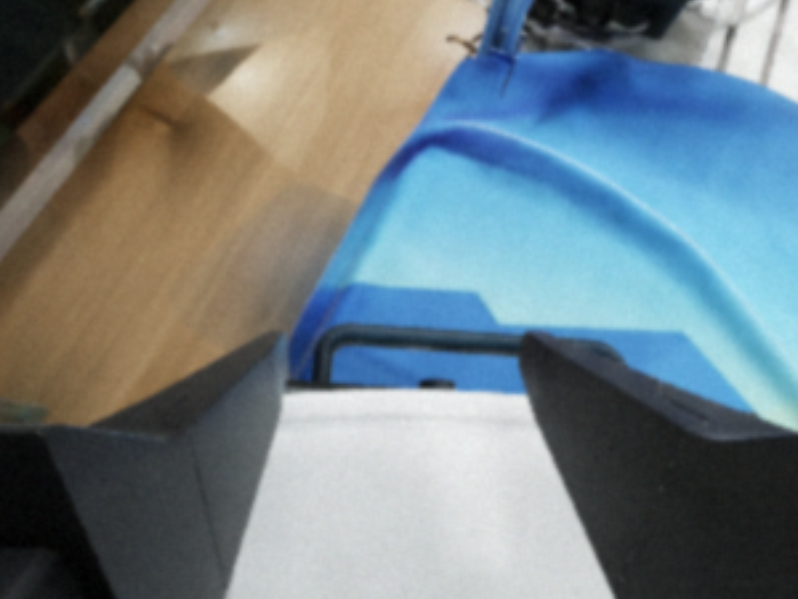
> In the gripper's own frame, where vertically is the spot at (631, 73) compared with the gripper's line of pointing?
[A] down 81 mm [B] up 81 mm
[B]
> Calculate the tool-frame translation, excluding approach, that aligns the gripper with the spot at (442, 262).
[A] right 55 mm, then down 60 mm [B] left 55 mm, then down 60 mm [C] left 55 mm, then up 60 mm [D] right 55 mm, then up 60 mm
[A]
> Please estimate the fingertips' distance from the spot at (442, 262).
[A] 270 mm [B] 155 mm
[A]
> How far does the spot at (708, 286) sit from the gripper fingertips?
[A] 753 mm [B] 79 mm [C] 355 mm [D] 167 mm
[C]
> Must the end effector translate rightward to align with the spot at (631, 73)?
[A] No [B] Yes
[B]
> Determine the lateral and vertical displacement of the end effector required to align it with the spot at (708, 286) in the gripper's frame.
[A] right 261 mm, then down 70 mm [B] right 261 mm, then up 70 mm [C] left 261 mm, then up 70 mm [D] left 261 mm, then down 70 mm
[A]
